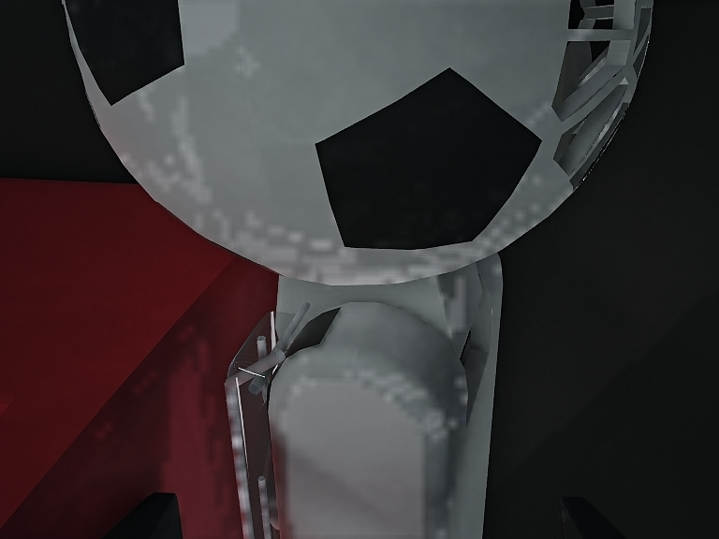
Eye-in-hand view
the spot at pixel (x=375, y=521) distance to camera	11.5 cm
the spot at pixel (x=714, y=190) distance to camera	13.7 cm
the spot at pixel (x=224, y=141) distance to camera	7.9 cm
the spot at pixel (x=151, y=409) distance to camera	10.4 cm
the spot at pixel (x=709, y=218) distance to camera	13.9 cm
the spot at pixel (x=230, y=220) distance to camera	8.7 cm
